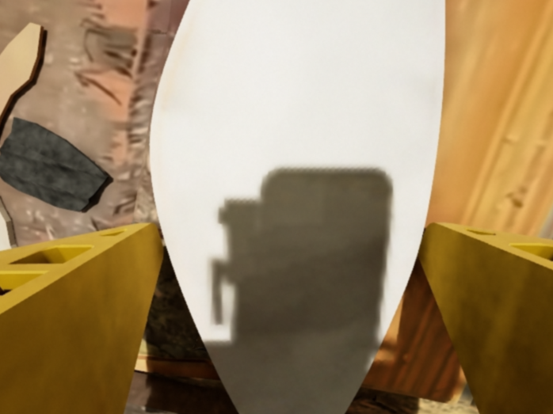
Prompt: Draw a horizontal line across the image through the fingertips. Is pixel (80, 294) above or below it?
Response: Below

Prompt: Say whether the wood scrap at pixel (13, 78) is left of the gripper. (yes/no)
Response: Yes

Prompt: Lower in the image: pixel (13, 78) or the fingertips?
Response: The fingertips

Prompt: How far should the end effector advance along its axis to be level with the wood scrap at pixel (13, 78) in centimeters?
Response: 3.9 cm

